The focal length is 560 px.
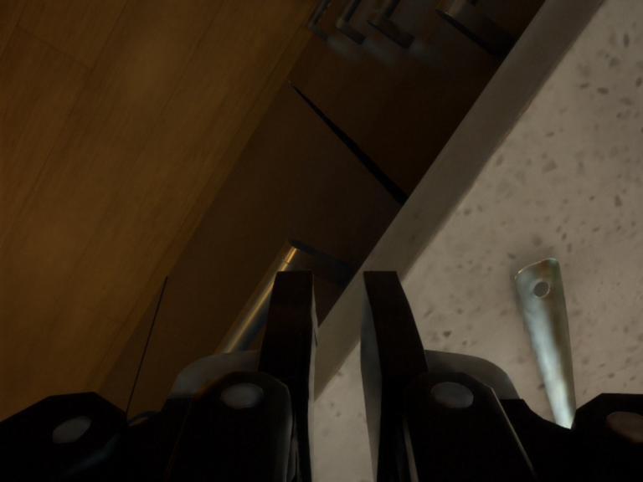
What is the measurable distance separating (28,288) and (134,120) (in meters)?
0.41

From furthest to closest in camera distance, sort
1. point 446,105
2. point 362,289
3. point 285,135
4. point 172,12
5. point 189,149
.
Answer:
point 189,149
point 172,12
point 285,135
point 446,105
point 362,289

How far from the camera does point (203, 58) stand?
100.6 centimetres

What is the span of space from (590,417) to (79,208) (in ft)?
3.69

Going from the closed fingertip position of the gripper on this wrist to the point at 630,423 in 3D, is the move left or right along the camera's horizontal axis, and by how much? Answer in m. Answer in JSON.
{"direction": "right", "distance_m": 0.030}

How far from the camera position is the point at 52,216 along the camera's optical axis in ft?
3.50

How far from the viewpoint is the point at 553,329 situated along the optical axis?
196 millimetres

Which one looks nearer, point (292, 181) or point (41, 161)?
point (292, 181)

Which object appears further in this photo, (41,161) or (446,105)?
(41,161)

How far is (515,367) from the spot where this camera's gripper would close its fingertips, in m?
0.12

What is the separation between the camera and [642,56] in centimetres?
17.0

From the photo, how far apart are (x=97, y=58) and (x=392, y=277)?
1023 millimetres

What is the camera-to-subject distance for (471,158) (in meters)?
0.18

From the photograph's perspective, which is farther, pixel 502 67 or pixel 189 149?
pixel 189 149

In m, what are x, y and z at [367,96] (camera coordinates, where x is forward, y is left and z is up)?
(0.411, -0.034, 0.107)

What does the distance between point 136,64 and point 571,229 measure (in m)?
0.96

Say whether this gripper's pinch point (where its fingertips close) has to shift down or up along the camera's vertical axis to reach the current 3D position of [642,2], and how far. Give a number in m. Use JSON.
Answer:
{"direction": "up", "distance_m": 0.086}

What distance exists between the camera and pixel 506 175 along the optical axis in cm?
17.7

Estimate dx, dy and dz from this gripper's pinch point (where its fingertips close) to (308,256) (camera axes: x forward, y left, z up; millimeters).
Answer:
(144, 9, 8)

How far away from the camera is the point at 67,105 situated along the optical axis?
1.00 m

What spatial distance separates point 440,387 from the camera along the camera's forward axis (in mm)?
66

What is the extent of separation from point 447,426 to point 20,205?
3.784 ft

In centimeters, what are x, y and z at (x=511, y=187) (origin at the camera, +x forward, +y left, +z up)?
(17.9, -6.1, 1.7)

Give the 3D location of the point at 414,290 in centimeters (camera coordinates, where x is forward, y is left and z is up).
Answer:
(18.7, -3.1, -1.7)

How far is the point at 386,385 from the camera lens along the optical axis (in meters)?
0.07

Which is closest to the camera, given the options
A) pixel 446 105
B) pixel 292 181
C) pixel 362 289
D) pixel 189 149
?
pixel 362 289

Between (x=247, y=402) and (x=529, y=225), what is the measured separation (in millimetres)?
146
